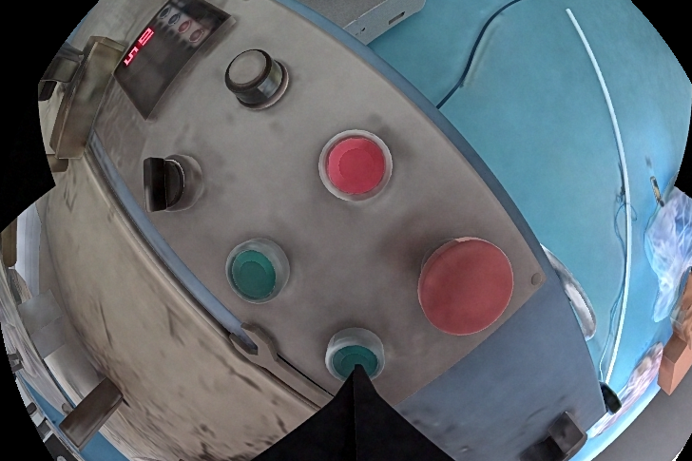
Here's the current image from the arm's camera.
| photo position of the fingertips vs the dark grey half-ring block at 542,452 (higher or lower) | Higher |
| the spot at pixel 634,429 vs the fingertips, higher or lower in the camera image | Lower |
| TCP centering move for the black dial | Left: 40 mm / up: 128 mm |
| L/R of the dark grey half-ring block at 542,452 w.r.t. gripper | Right |
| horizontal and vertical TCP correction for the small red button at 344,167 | Left: 5 mm / up: 90 mm |
